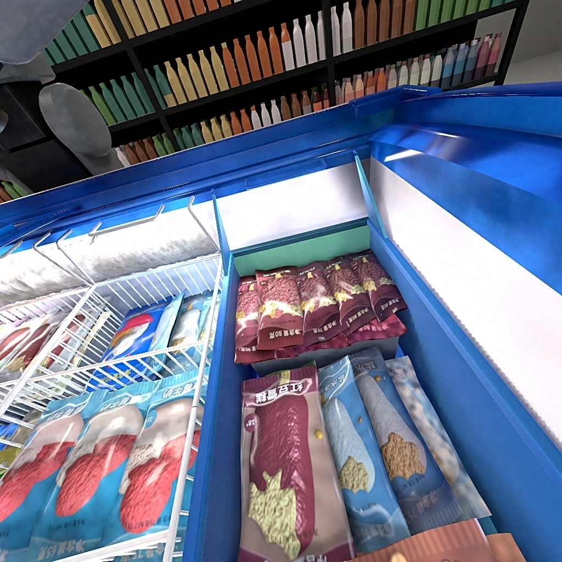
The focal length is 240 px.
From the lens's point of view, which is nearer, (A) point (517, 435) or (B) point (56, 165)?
(A) point (517, 435)

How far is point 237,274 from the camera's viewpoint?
47.4 cm

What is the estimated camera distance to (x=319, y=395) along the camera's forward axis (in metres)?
0.310

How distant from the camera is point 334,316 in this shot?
0.357m

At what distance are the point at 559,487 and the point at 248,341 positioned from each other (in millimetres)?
312

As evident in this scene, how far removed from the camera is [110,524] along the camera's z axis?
0.728 feet

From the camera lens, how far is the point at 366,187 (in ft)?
1.218

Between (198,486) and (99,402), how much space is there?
0.227 m

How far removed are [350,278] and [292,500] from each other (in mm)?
297

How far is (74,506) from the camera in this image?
234 mm

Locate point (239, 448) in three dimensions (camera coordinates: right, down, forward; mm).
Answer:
(-52, 209, 294)

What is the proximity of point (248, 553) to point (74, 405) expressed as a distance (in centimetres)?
29.4

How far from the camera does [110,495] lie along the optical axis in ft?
0.781

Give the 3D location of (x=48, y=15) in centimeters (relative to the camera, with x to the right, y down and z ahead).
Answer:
(-24.3, -27.8, 24.7)

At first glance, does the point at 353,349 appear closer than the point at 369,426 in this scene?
No

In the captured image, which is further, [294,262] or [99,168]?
[99,168]

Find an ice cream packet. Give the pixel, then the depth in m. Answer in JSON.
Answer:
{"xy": [60, 515], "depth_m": 0.233}

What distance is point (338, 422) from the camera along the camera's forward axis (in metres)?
0.282
